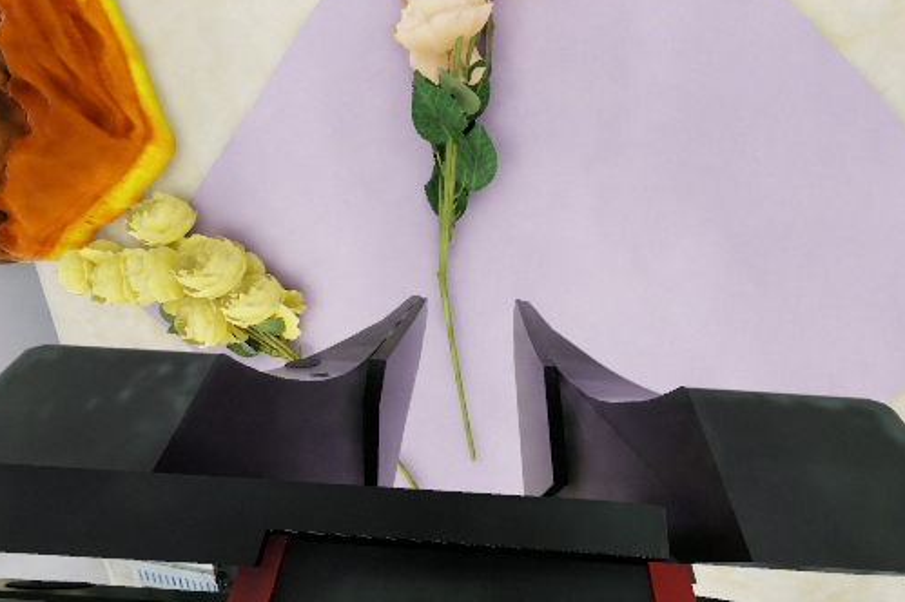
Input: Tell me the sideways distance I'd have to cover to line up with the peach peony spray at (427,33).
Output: 37 mm left
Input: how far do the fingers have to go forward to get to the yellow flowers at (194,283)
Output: About 80 mm
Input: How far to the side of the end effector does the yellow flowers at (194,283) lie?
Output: 232 mm left
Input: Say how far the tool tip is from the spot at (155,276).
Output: About 309 mm
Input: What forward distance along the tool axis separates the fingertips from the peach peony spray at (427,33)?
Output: About 171 mm
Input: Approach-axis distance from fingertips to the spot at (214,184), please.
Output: About 173 mm
